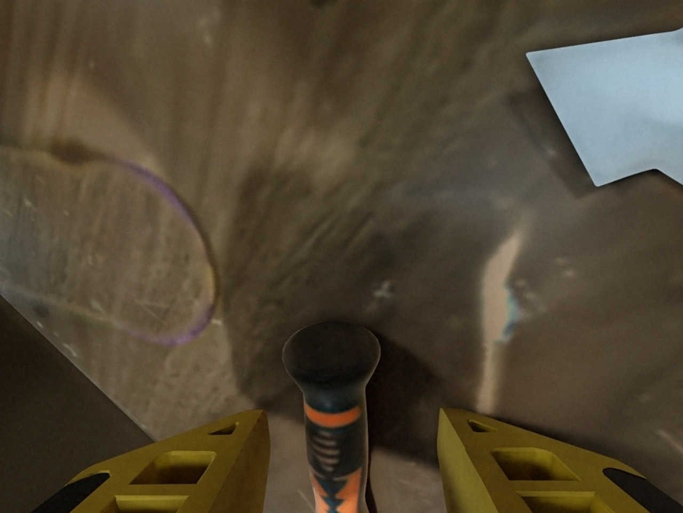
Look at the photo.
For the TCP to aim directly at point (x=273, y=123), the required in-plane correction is 1.7 cm to the left and 6.8 cm up.
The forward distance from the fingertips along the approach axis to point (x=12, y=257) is 4.7 cm.
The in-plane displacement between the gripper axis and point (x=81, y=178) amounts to 7.5 cm to the left and 5.3 cm up.
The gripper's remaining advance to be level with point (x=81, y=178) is 3.1 cm.
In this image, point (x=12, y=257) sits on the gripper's left.
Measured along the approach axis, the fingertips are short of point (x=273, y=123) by 1.1 cm.
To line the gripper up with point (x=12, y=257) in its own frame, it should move 11.8 cm to the left and 2.4 cm up.
